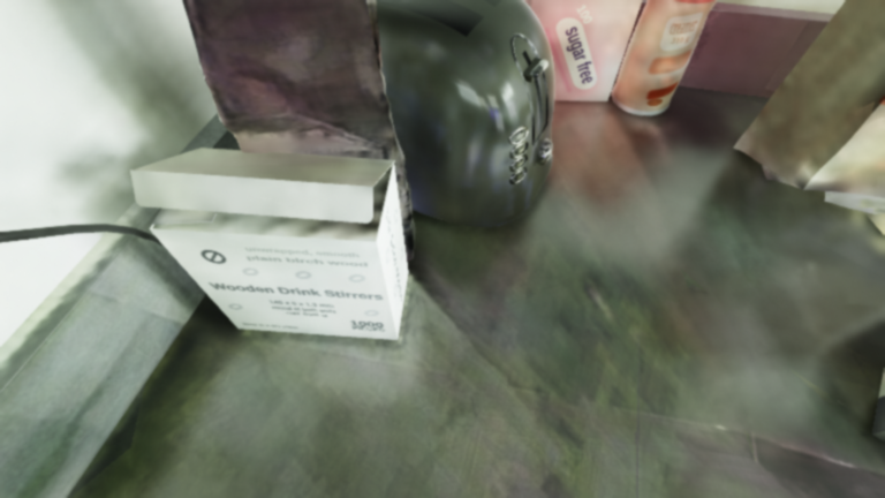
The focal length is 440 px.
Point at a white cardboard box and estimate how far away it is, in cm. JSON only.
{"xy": [294, 240], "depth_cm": 26.7}
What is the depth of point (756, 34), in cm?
51.6
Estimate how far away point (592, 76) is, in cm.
54.1
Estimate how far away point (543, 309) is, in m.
0.391
